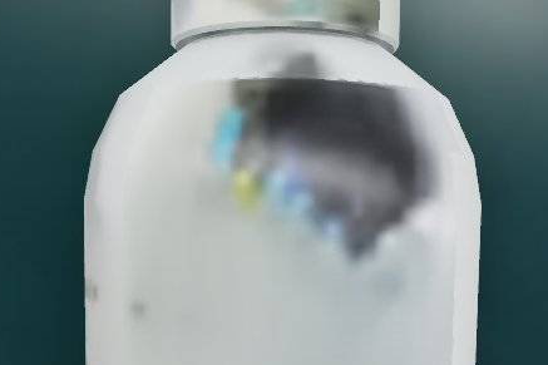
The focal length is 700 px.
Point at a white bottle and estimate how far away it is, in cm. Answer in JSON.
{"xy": [319, 185], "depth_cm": 6.4}
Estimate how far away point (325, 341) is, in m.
0.065
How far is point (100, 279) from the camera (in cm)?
7.3
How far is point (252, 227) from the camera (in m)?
0.064
